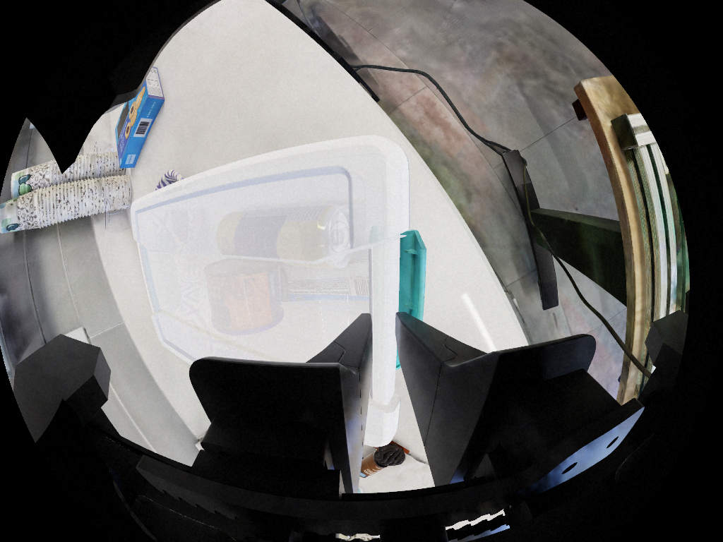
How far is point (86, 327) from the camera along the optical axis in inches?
11.35

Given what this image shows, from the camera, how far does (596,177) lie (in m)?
0.707

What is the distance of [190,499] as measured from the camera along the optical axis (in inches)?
0.88

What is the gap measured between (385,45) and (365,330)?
134.5 centimetres

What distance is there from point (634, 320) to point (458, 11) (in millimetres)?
1389

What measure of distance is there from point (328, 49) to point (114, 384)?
84.7 centimetres

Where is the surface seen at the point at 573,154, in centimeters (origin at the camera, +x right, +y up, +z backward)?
(89.6, 49.3, -72.8)

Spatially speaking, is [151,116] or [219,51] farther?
[151,116]

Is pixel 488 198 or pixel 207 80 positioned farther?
pixel 488 198

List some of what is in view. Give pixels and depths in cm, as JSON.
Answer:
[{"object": "brown packet", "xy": [387, 459], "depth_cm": 28.6}, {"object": "blue cardboard box", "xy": [149, 101], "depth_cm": 28.5}]

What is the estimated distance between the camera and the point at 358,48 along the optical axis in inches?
35.82

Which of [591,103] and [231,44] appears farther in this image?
[231,44]

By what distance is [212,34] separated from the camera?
242 mm

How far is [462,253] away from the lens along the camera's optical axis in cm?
21.8

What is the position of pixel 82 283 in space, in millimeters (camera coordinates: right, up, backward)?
(-604, -27, -309)

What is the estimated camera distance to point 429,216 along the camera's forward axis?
220mm

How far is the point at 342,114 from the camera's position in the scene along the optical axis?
0.725 ft

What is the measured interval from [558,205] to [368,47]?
113.2 centimetres
